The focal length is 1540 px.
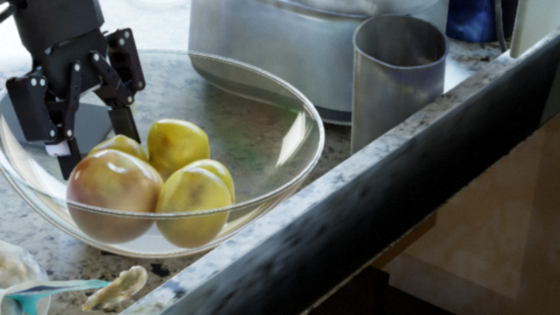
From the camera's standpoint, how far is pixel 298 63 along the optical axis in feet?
4.936

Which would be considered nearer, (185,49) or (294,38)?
(294,38)

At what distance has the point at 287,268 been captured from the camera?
4.005 ft

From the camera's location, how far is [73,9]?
51.55 inches

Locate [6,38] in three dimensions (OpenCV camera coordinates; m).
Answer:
(-0.296, -0.129, 1.669)

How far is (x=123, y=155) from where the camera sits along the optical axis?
4.255 ft

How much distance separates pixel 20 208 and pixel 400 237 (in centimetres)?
34.0

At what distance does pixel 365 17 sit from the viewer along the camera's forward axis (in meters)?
1.472

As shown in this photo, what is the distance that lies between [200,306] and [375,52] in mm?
415

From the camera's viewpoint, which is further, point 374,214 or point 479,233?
point 479,233

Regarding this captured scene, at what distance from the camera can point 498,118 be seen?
4.827 ft

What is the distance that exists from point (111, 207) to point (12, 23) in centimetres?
49.9

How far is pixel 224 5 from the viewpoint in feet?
4.994

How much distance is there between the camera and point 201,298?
1.126 metres

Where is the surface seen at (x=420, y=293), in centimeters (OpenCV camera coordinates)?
(24.4, 23.6, 267.2)

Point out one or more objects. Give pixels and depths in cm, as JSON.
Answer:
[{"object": "dark grey cable", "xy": [499, 18], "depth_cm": 154.5}]

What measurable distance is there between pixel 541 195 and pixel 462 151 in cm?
104.6

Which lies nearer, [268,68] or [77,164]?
[77,164]
